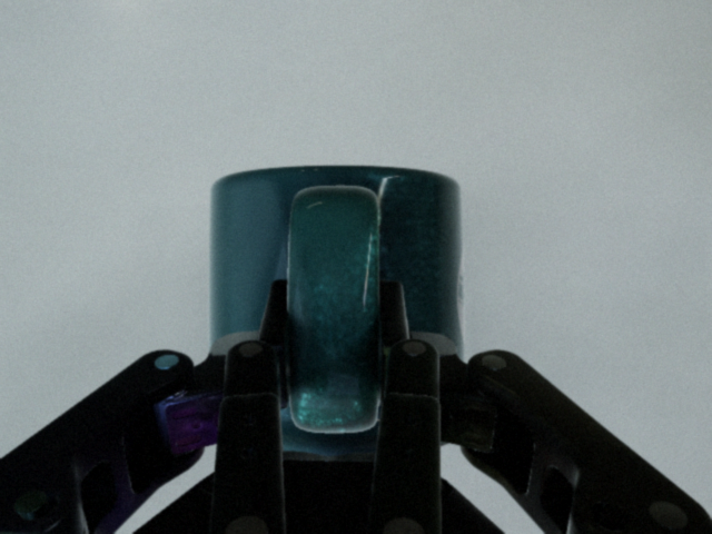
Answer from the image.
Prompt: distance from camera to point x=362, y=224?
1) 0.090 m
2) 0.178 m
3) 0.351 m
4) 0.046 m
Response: 2

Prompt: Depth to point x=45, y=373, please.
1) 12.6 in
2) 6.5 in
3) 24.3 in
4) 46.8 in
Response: 1

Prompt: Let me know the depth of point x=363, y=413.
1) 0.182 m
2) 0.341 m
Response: 1

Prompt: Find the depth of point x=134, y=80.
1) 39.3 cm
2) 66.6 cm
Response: 1

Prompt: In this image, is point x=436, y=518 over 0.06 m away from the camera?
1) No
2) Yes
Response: 2

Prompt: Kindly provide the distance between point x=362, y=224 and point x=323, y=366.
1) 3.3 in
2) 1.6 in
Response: 2

